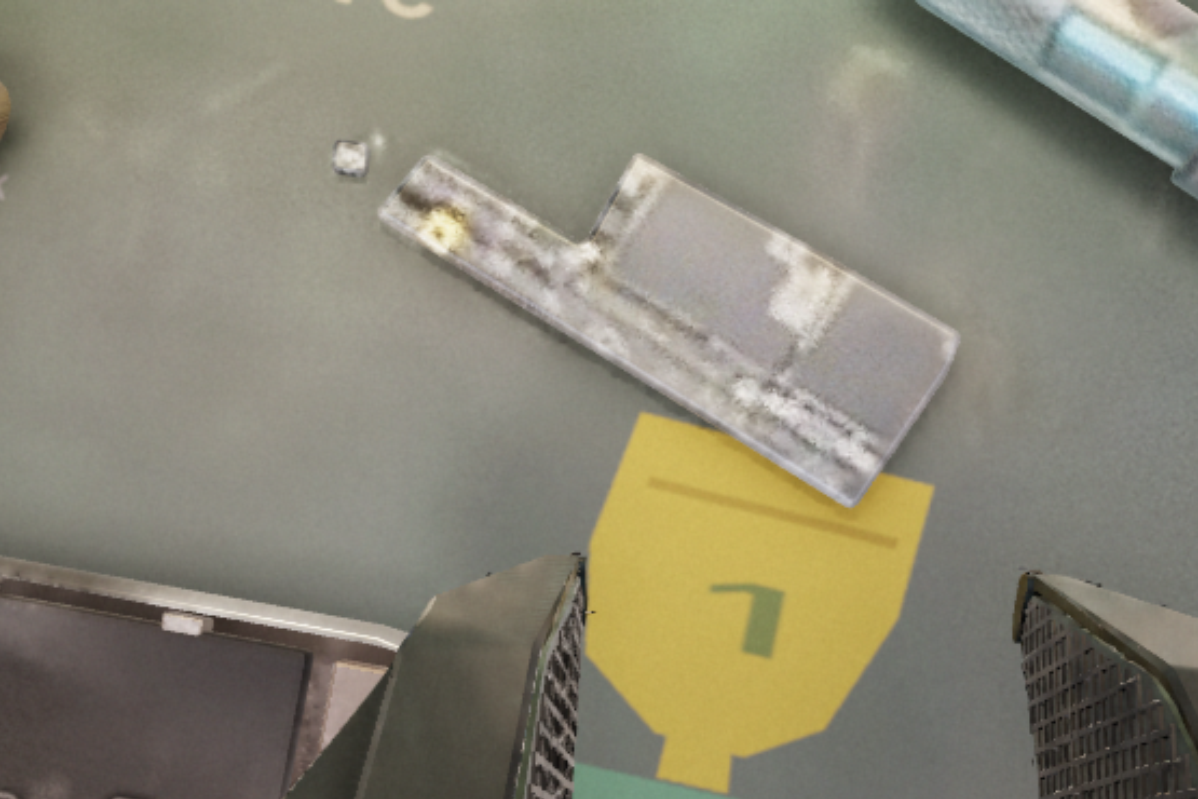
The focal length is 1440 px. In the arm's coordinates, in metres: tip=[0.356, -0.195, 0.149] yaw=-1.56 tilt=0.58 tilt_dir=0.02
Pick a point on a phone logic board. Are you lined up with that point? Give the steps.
Phone logic board: pixel (767, 355)
Where the gripper would land: (737, 586)
Offset right in the image ≈ 0.002 m
Offset up in the image ≈ 0.028 m
Image right, in the arm's axes = (cos(yaw), sin(yaw)) = (cos(-1.56), sin(-1.56)) = (0.011, -1.000)
Image up, in the arm's axes = (-sin(yaw), cos(yaw)) = (1.000, 0.011)
Move = offset right * image right + offset up * image up = 0.002 * (0.011, -1.000) + 0.028 * (1.000, 0.011) = (0.028, -0.002) m
Goal = tip + move = (0.356, -0.195) + (0.028, -0.002) = (0.384, -0.197) m
Distance to move = sqrt(0.028^2 + (-0.002)^2) = 0.028 m
Lined up (within 0.02 m)? 0.028 >= 0.02, so no
